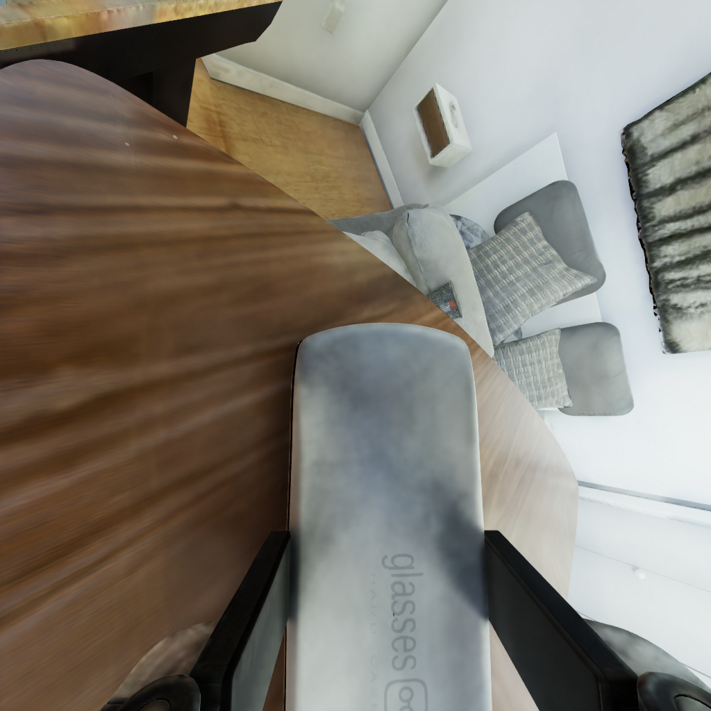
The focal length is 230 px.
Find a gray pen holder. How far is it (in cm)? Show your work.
Position in the image: (450, 282)
Endpoints: (438, 288), (456, 318)
Apparent size = √((456 − 438)² + (318 − 288)²) = 35 px
Real size ≈ 10.5 cm
Depth = focal length × real size / apparent size = 230 × 10.5 / 35 = 69.0 cm
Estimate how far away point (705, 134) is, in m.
0.978
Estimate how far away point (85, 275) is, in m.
0.064
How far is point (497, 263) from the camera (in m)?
1.165
